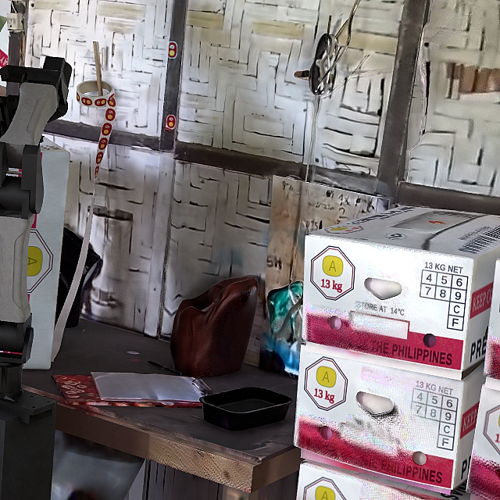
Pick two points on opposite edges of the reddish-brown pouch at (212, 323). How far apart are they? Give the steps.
True size ≈ 19.5 cm
Edges: (175, 316), (251, 331)
Size in pixels = √((251 − 175)² + (331 − 316)²) = 77 px
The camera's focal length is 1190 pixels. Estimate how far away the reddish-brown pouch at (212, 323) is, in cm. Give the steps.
Distance from the camera = focal length × true size ÷ size in pixels = 1190 × 19.5 ÷ 77 = 301.4 cm
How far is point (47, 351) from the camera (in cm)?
280.7
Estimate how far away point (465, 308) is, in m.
2.190
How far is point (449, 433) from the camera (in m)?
2.260
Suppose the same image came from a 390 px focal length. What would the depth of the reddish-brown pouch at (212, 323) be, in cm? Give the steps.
Distance from the camera = focal length × true size ÷ size in pixels = 390 × 19.5 ÷ 77 = 98.8 cm
